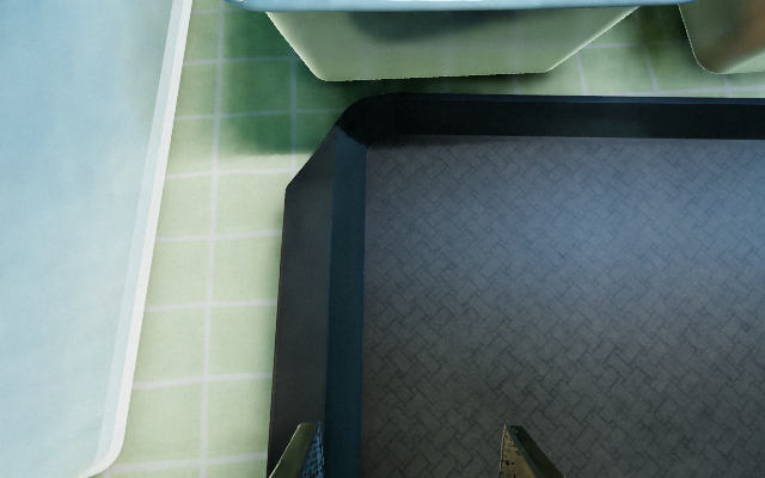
**how far ahead of the gripper tips is point 303,41 along its axis
Report lengths in millimeters. Tell me briefly.**
126 millimeters more.

**how far sideways is point 232,189 from the tool tip
Report lengths in millimeters. Tell me briefly.**
From here, 100 millimeters to the left.

**How far must the fingertips go to be at point 204,359 in millimeters? Tell me briefly.**
My estimate: 136 millimeters.

**Approach-axis distance from fingertips to point 232,189, please. Report lengths in millimeters. Tell me briefly.**
I'd say 133 millimeters.

**Please tell me how far I should go up or down in the gripper's frame to center on point 232,189. Report lengths in millimeters. Tell me briefly.**
That's 49 millimeters up, gripper frame.

**Point 303,41 is the target. How far do I shift sideways and vertically to align in millimeters? Tell me briefly.**
About 50 millimeters to the left and 128 millimeters up.

